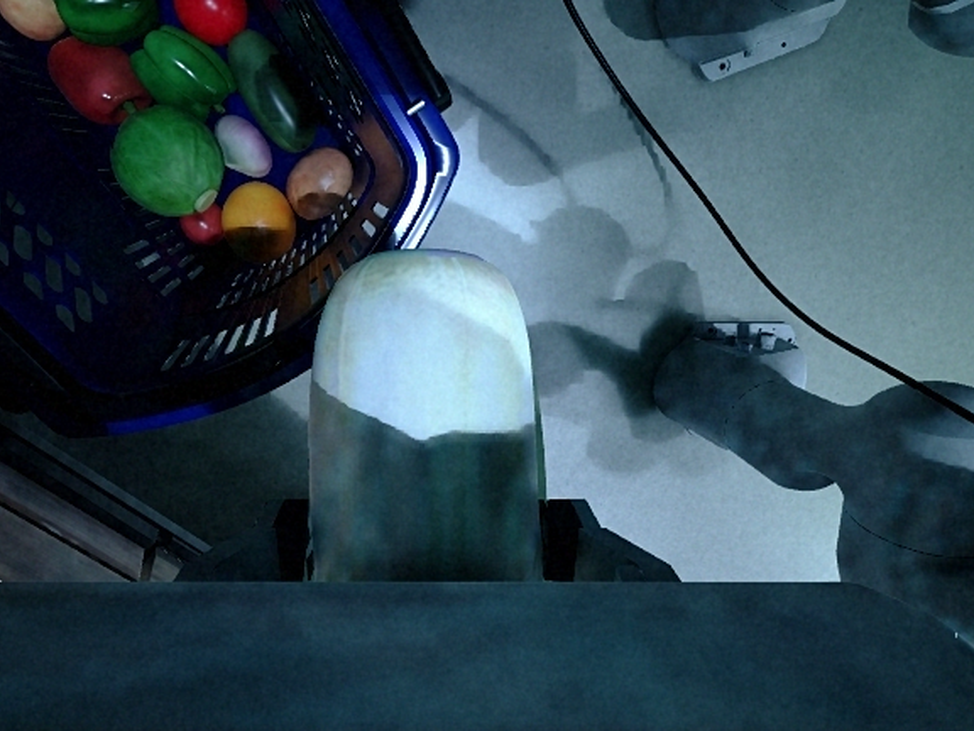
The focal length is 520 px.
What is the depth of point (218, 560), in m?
0.125
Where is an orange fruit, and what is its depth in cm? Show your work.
Position in the image: (257, 222)
Edge pixels: (240, 186), (276, 258)
Span in the image = sqrt((276 - 240)**2 + (258 - 186)**2) = 80 px
Real span ~ 8.3 cm
Distance = focal length * real span / span in the image = 520 * 8.3 / 80 = 54.0 cm
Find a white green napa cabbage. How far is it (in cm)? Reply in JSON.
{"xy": [383, 381], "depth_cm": 12.0}
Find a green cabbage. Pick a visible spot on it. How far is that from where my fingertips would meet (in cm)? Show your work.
Where the fingertips would meet: at (427, 516), depth ~ 16.1 cm
Green cabbage: at (158, 136), depth ~ 47.9 cm
Forward = object depth - fingertip depth = 47.9 - 16.1 = 31.8 cm
Right of the fingertips ~ -25.0 cm
Down from the fingertips ~ -26.0 cm
Straight-line distance = sqrt(forward**2 + right**2 + down**2) = sqrt(31.8**2 + (-25.0)**2 + (-26.0)**2) = 48.1 cm
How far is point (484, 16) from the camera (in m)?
0.588
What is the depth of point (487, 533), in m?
0.123
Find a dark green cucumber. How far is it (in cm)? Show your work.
Position in the image: (262, 71)
Edge pixels: (247, 104), (297, 76)
Span in the image = sqrt((297 - 247)**2 + (104 - 76)**2) = 57 px
Real span ~ 5.9 cm
Distance = focal length * real span / span in the image = 520 * 5.9 / 57 = 53.8 cm
